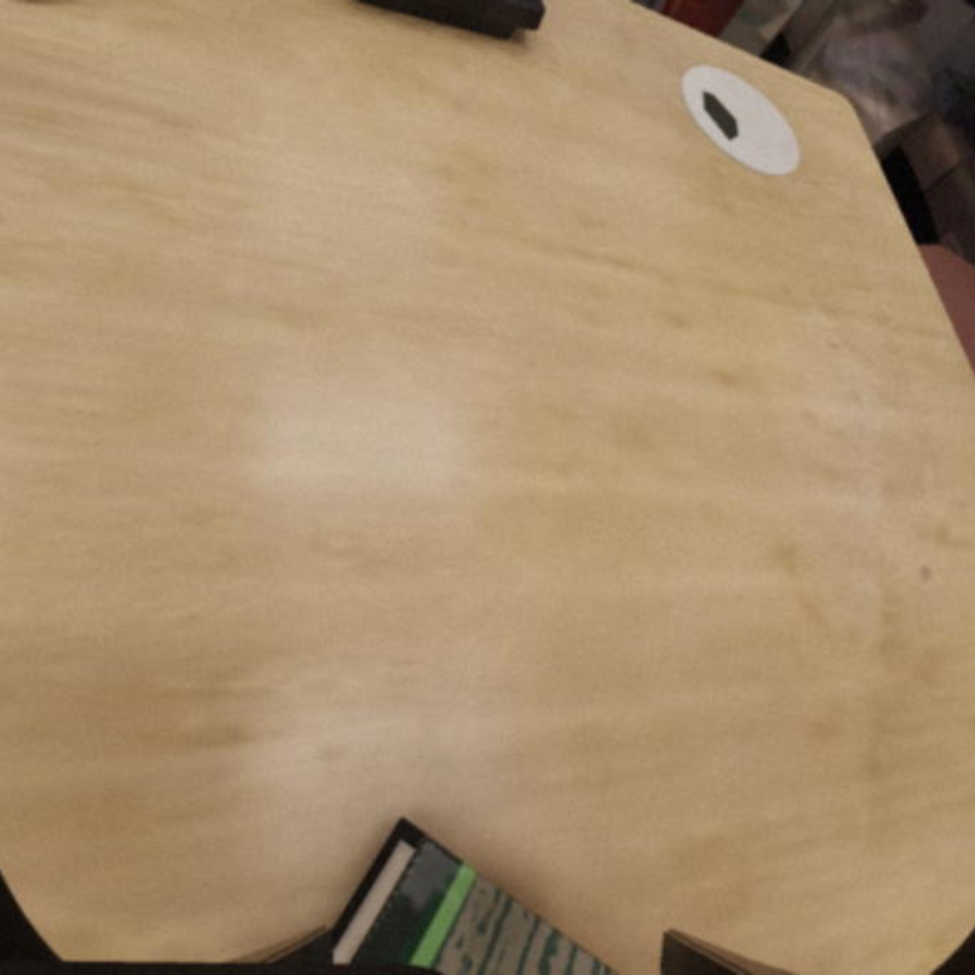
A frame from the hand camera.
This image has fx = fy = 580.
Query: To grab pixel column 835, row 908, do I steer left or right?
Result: right
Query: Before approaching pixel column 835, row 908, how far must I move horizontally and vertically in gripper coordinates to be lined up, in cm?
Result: 11.9 right; 6.2 down
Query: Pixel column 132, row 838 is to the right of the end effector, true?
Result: No
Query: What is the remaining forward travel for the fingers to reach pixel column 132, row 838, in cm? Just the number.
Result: 1.7
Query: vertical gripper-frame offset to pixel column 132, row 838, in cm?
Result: 1.3 up
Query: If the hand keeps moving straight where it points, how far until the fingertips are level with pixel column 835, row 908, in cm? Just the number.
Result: 6.4
